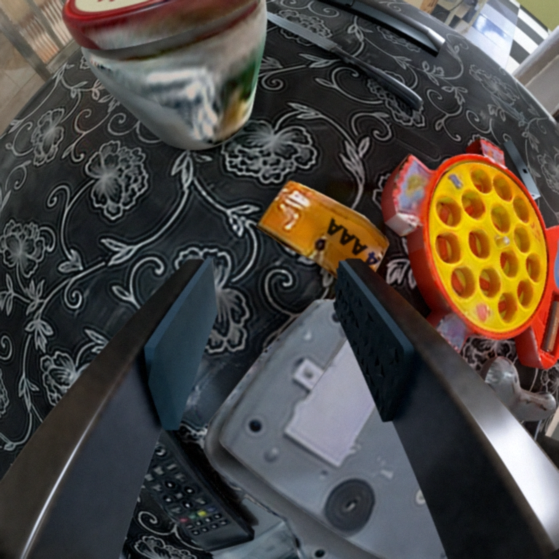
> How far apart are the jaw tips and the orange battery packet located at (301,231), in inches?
Roughly 3.9 inches.
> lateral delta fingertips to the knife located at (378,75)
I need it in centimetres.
Right: 9.4 centimetres.
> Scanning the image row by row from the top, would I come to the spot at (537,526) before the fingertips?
No.
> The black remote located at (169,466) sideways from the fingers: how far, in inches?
Left: 2.7 inches.
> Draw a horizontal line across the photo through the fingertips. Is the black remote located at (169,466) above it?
No.
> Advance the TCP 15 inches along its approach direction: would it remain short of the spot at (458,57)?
No.
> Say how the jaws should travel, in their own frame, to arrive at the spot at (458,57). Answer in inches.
Right: 8.7 inches, then up: 8.0 inches, then forward: 8.2 inches.
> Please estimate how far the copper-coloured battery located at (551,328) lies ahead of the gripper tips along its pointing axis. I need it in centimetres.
Roughly 4.8 centimetres.
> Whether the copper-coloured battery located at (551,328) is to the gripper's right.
Yes.
